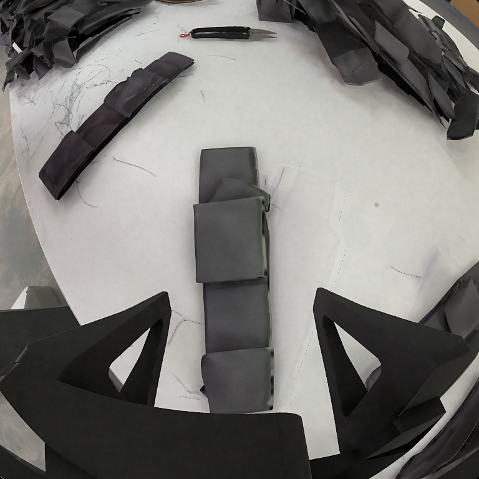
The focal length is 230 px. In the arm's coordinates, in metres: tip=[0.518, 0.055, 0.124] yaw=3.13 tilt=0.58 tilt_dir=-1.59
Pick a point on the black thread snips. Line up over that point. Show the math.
Black thread snips: pixel (234, 32)
Where the gripper would land: (240, 296)
Error right in the picture ~ -0.007 m
Error up in the picture ~ 0.294 m
Picture right, in the arm's axes = (cos(yaw), sin(yaw)) = (cos(3.13), sin(3.13)) = (-1.000, 0.012)
Picture up, in the arm's axes = (-sin(yaw), cos(yaw)) = (-0.012, -1.000)
Move = error right * picture right + error up * picture up = -0.007 * (-1.000, 0.012) + 0.294 * (-0.012, -1.000) = (0.003, -0.294) m
New position = tip + move = (0.518, 0.055) + (0.003, -0.294) = (0.521, -0.239) m
Length of the move = sqrt(0.003**2 + (-0.294)**2) = 0.294 m
Lined up before moving (within 0.02 m)? 0.294 >= 0.02, so no
